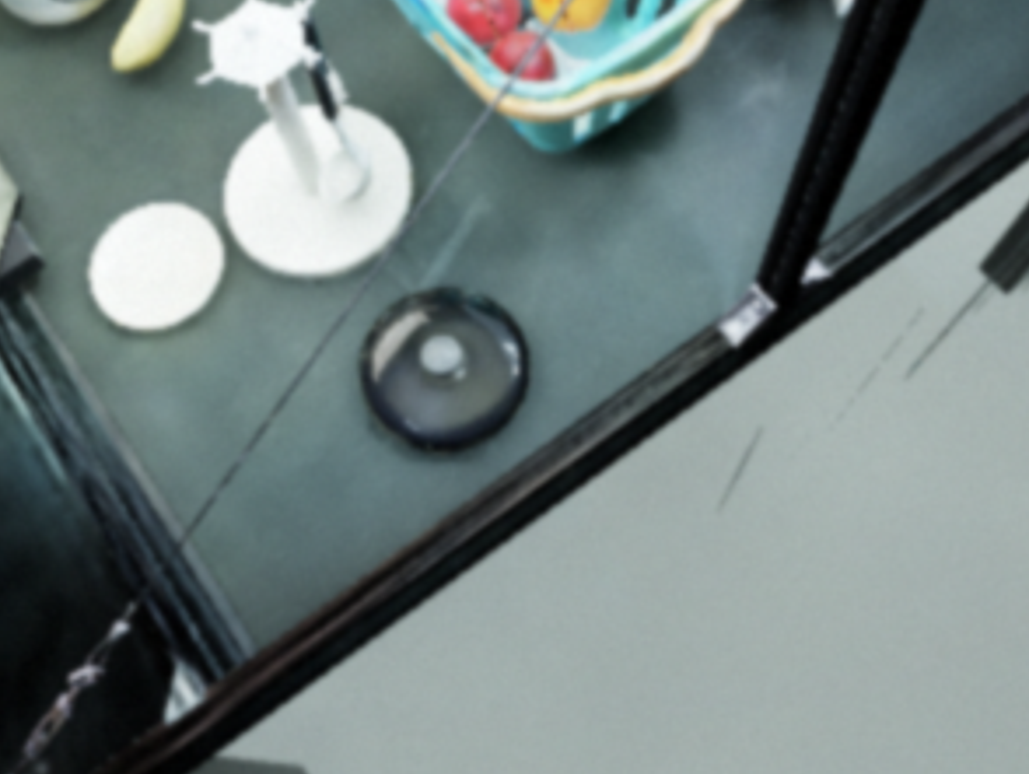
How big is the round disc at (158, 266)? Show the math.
Real size ≈ 9.7 cm
Edge pixels: (91, 266), (219, 266)
Size in pixels = 219 - 91 = 128 px
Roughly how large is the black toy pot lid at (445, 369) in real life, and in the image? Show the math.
Real size ≈ 11.7 cm
Edge pixels: (357, 369), (532, 369)
Size in pixels = 532 - 357 = 175 px
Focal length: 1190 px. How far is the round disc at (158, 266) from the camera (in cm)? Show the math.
Distance = focal length · real size / size in pixels = 1190 · 9.7 / 128 = 90.2 cm
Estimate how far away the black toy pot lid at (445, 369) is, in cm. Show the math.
Distance = focal length · real size / size in pixels = 1190 · 11.7 / 175 = 79.6 cm
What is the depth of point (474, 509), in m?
0.76
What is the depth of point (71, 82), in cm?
95.1
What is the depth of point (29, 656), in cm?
78.9
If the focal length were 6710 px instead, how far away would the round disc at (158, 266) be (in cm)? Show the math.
Distance = focal length · real size / size in pixels = 6710 · 9.7 / 128 = 508.5 cm
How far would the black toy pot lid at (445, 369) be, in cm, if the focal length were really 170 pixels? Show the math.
Distance = focal length · real size / size in pixels = 170 · 11.7 / 175 = 11.4 cm
